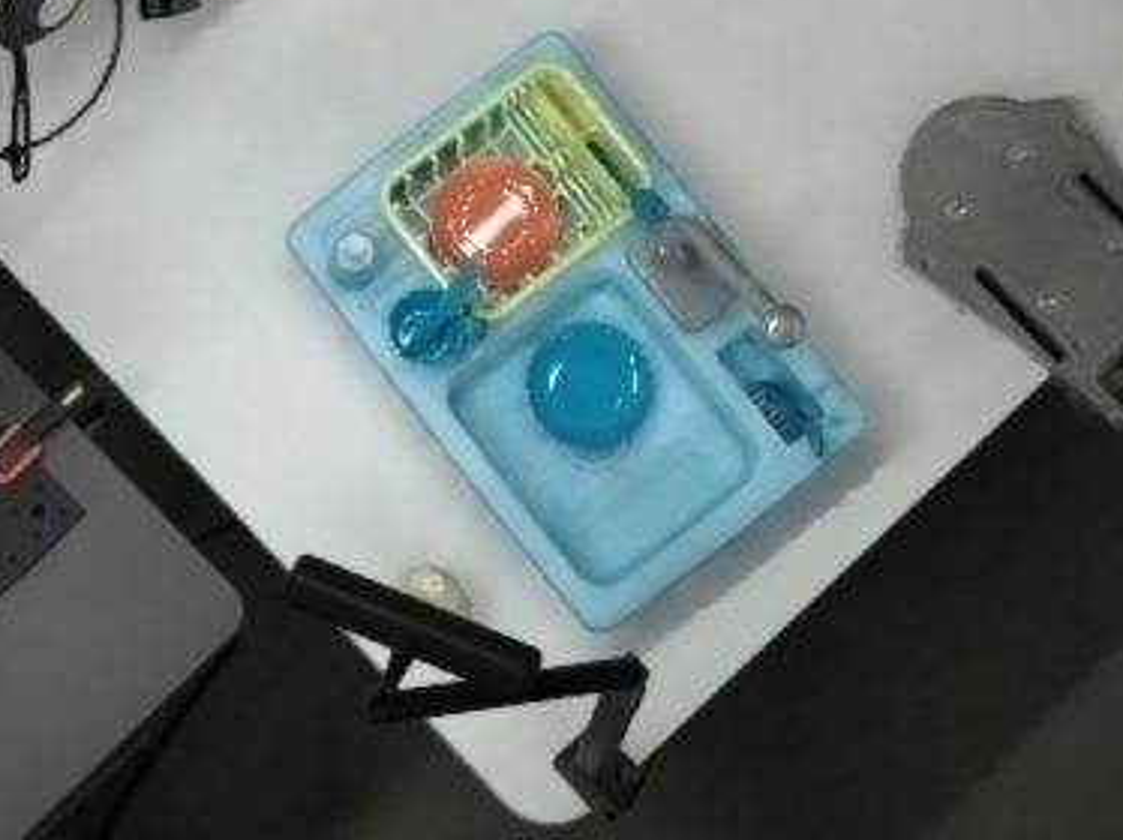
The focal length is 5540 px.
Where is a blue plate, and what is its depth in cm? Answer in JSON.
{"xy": [578, 364], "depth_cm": 420.6}
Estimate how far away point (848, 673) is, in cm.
486.2
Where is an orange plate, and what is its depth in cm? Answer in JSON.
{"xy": [484, 223], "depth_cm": 422.0}
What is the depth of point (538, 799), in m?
4.179
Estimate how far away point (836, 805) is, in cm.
483.8
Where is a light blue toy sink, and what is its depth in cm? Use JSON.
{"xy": [617, 517], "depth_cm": 418.7}
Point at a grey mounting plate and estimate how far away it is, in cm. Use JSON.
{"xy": [1019, 202], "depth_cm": 426.3}
